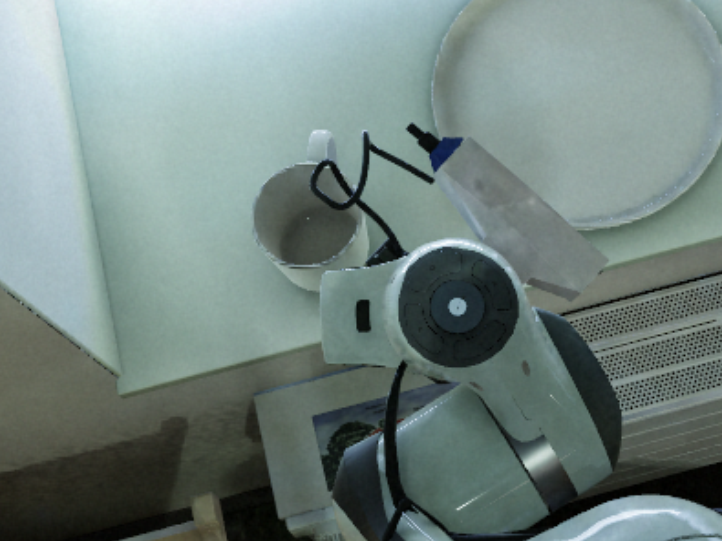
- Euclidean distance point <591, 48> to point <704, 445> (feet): 2
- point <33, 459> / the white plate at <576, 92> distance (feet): 2
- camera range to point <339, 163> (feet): 4
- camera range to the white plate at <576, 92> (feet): 4
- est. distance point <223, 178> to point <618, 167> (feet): 1
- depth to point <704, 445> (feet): 5
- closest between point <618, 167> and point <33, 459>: point <618, 167>
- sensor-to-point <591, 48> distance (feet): 4
